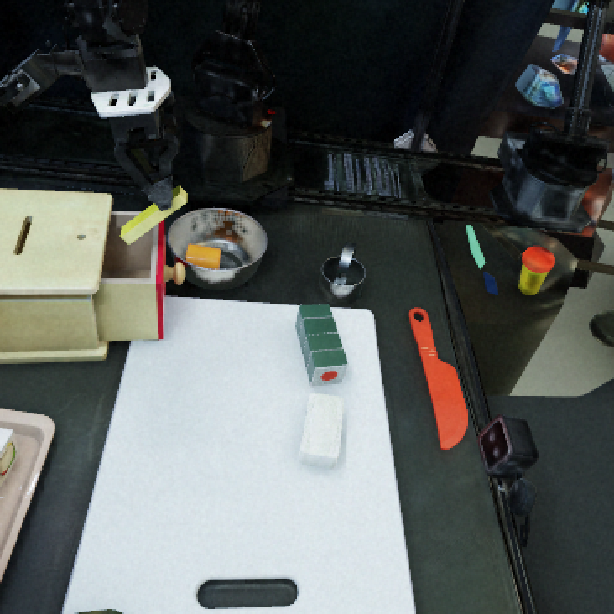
Could you estimate how far the yellow block at (140, 223) is from the camera?
Answer:
603 mm
How far away from the viewer does the spot at pixel (249, 277) sit?
Answer:
753 mm
Identify whichever of the metal bowl at (222, 223) and the white cutting board at (173, 453) lies farther from the camera.
Answer:
The metal bowl
What is the depth value of the wooden box at (62, 262)?
Answer:
598 mm
How far does the camera sit from the spot at pixel (136, 604)?
Answer:
497 mm
